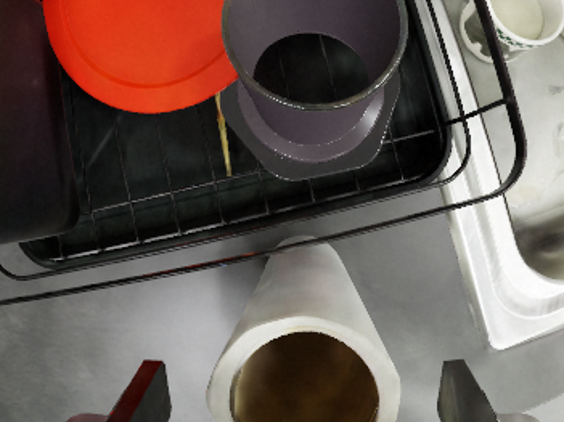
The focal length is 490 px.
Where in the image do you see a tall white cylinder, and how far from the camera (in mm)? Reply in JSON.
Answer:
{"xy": [314, 392], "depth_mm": 174}

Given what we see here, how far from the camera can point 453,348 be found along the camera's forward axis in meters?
0.326

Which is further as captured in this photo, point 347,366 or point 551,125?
point 551,125

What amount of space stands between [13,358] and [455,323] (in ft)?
1.123

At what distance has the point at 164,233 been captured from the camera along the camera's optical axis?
29.4 cm

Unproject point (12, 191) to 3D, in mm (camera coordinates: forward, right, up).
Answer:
(218, -135, 7)

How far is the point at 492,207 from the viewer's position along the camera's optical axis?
1.048ft

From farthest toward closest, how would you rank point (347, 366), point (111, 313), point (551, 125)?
point (551, 125) → point (111, 313) → point (347, 366)

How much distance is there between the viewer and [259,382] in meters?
0.163

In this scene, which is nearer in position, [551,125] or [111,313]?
[111,313]

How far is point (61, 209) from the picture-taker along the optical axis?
0.258m

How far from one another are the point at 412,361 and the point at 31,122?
0.954 feet

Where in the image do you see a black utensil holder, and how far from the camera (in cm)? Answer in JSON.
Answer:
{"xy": [16, 142], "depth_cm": 22.7}

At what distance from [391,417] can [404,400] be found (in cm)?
22.8

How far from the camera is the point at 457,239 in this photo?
1.051 feet

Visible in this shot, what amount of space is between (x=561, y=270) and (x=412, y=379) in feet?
0.517

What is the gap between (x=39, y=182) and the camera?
0.242 meters

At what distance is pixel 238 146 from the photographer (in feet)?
1.015

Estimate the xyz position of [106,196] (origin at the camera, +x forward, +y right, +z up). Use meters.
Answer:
(0.315, -0.119, 0.008)
